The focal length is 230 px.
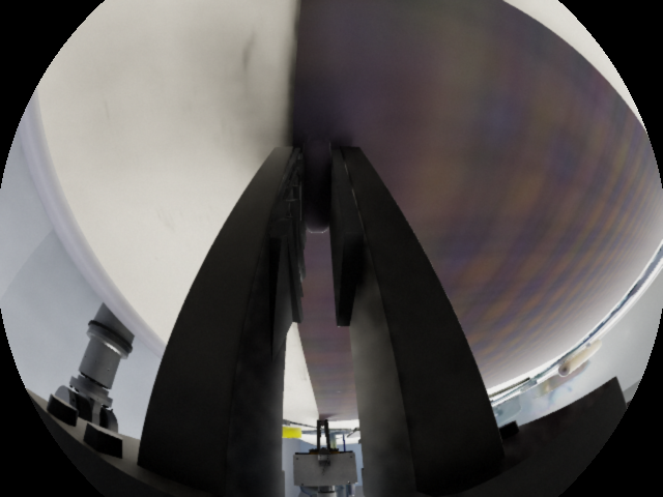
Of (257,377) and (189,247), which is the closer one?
(257,377)

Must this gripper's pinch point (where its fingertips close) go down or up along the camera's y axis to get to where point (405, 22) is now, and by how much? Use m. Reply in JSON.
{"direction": "up", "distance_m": 0.055}

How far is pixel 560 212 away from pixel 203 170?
21.6 cm

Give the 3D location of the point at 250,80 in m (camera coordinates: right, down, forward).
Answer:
(-0.030, -0.062, 0.066)

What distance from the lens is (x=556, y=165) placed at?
0.266ft

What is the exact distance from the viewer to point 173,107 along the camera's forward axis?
67 millimetres

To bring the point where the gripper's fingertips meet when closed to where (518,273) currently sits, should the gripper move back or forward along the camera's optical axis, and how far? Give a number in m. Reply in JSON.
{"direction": "forward", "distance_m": 0.064}

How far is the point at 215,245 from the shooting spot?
0.030 m

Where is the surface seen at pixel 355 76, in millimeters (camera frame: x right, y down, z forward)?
(8, -56, 61)

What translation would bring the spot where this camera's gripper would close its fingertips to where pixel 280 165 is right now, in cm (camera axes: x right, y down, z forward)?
(-0.8, 0.0, -2.3)

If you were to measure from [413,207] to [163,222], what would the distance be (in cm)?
12.9

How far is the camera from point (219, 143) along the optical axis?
0.081m

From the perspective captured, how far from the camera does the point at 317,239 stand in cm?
10.0

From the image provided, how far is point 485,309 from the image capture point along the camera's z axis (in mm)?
169

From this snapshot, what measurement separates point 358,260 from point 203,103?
8.6cm

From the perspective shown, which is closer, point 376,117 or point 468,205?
point 376,117

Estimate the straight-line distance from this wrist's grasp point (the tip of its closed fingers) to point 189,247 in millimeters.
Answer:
88

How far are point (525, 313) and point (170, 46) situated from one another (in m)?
0.355

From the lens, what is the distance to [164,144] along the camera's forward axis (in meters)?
0.077

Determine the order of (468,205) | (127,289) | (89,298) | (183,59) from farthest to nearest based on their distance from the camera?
1. (89,298)
2. (127,289)
3. (468,205)
4. (183,59)

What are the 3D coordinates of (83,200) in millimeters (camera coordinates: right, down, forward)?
(-157, -30, 84)

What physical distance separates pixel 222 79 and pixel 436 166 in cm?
9.2

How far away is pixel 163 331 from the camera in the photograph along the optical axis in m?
0.182

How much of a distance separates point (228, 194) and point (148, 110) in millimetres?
57

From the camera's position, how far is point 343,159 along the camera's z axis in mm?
60

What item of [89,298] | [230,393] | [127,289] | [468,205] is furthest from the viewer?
[89,298]

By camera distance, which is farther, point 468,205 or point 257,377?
point 468,205
